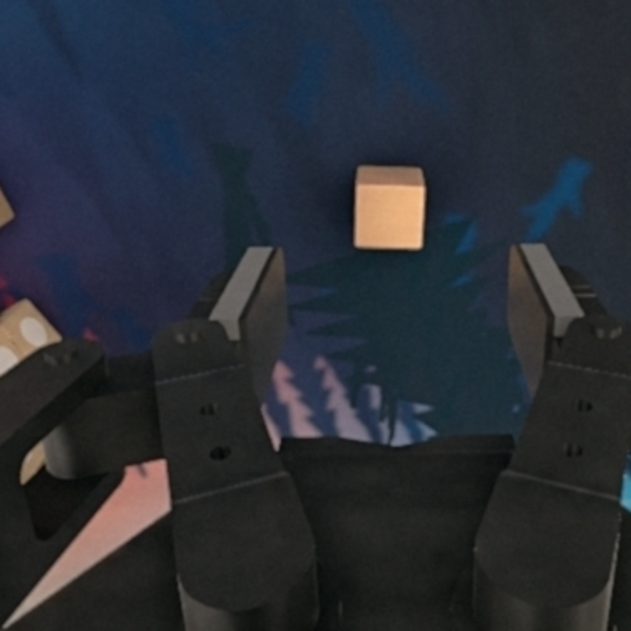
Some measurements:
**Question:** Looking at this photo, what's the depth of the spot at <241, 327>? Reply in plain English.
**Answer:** Estimated at 4.9 inches.

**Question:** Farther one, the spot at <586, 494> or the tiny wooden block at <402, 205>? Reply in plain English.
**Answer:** The tiny wooden block at <402, 205> is farther.

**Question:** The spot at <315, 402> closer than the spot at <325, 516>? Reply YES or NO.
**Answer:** NO

